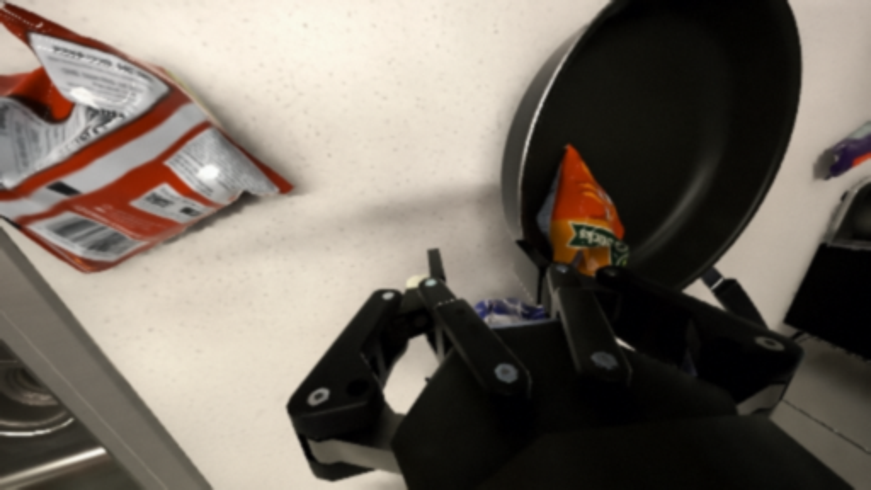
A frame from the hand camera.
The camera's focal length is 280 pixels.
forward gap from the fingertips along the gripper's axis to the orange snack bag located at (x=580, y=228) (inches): 2.0
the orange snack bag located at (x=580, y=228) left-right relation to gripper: right
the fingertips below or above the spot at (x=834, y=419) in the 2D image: above
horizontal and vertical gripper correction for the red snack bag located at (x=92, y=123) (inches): 7.5 to the left, 2.9 up
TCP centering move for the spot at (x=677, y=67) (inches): 8.6 to the right, 4.9 up
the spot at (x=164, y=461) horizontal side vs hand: left
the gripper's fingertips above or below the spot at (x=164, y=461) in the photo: above
